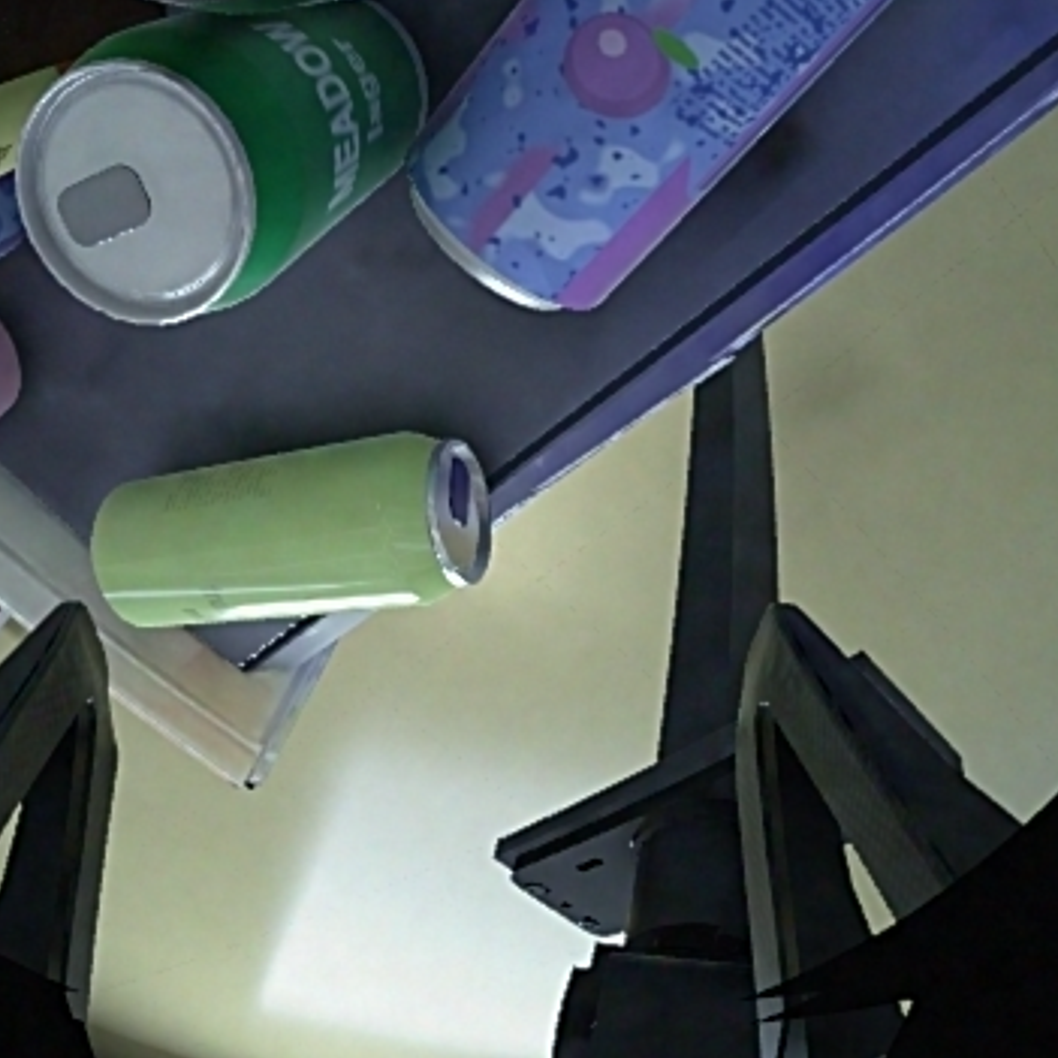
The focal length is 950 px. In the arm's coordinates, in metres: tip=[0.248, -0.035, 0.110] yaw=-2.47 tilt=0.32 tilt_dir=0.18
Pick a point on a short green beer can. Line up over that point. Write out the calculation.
Short green beer can: pixel (236, 137)
Spot straight below the gripper: (575, 267)
Offset right in the picture ≈ -0.059 m
Offset up in the picture ≈ 0.040 m
Picture right, in the arm's axes = (cos(yaw), sin(yaw)) = (cos(-2.47), sin(-2.47)) = (-0.783, -0.622)
Picture up, in the arm's axes = (-sin(yaw), cos(yaw)) = (0.622, -0.783)
Move = offset right × picture right + offset up × picture up = -0.059 × (-0.783, -0.622) + 0.040 × (0.622, -0.783) = (0.071, 0.005) m
Target = tip + move = (0.248, -0.035) + (0.071, 0.005) = (0.319, -0.030) m
Distance to move = √(0.071² + 0.005²) = 0.071 m
Lined up already (within 0.02 m)? 0.071 ≥ 0.02, so no
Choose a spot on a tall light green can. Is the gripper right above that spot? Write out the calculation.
Tall light green can: pixel (390, 550)
Spot straight below the gripper: (575, 267)
Offset right in the picture ≈ -0.048 m
Offset up in the picture ≈ -0.099 m
Picture right, in the arm's axes = (cos(yaw), sin(yaw)) = (cos(-2.47), sin(-2.47)) = (-0.783, -0.622)
Picture up, in the arm's axes = (-sin(yaw), cos(yaw)) = (0.622, -0.783)
Move = offset right × picture right + offset up × picture up = -0.048 × (-0.783, -0.622) + (-0.099) × (0.622, -0.783) = (-0.024, 0.107) m
Target = tip + move = (0.248, -0.035) + (-0.024, 0.107) = (0.224, 0.072) m
Distance to move = √((-0.024)² + 0.107²) = 0.110 m
Lined up (within 0.02 m)? 0.110 ≥ 0.02, so no
